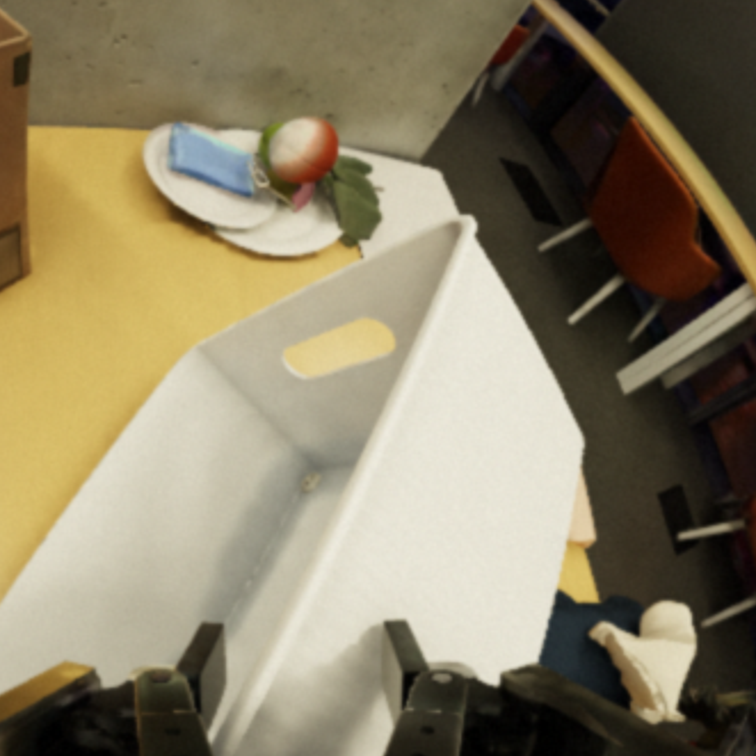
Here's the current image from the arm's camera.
jaw tips to the white cloth at x=654, y=661 forward along the gripper's pointing direction ... 22.9 centimeters
the white cloth at x=654, y=661 alignment move from the tool axis ... right by 31.0 centimeters / down by 15.4 centimeters
point x=291, y=519 lateral position vs fingertips ... left by 1.3 centimeters
fingertips to point x=206, y=531 ... 28.4 centimeters
